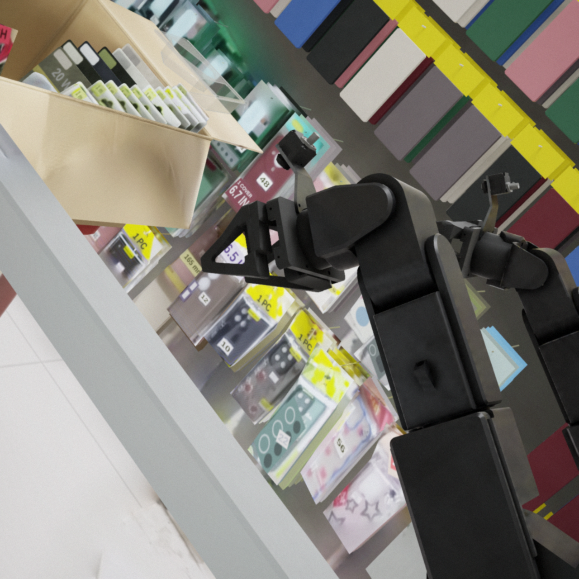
Estimate depth: the clear plastic tray @ 215,100. [cm] Answer: Roughly 143.9 centimeters from the viewpoint.
Estimate depth: the surface at 162,2. [cm] Answer: Roughly 211.1 centimeters from the viewpoint.
Estimate depth: the surface at 533,295. [cm] Answer: Roughly 123.6 centimeters from the viewpoint.
Estimate depth: the surface at 409,509. [cm] Answer: Roughly 79.1 centimeters from the viewpoint.
